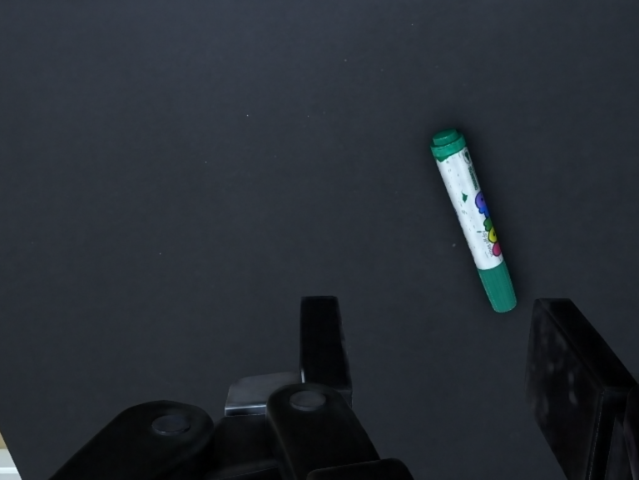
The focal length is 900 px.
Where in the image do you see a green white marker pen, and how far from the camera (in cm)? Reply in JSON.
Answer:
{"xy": [456, 171], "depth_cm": 51.5}

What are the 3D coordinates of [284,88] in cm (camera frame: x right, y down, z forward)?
(-2.1, -9.0, 53.6)

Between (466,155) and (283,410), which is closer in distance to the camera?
(283,410)

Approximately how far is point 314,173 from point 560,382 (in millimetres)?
410

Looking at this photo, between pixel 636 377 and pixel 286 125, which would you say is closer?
pixel 636 377

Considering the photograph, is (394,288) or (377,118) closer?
(377,118)

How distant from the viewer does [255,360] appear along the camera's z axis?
2.059 feet

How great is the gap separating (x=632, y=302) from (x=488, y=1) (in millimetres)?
203

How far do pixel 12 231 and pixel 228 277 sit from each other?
155 mm

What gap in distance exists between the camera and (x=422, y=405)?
61.4 cm

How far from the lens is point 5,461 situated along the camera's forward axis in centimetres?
174.6

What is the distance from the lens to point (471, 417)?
0.610 m

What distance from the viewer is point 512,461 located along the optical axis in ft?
2.029

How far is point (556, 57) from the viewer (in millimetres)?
495

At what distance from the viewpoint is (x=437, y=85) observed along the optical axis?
0.515 meters

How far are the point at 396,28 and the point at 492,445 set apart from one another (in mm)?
290

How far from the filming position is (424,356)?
59.7 cm

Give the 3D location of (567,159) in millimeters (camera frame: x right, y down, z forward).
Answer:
(142, -46, 518)
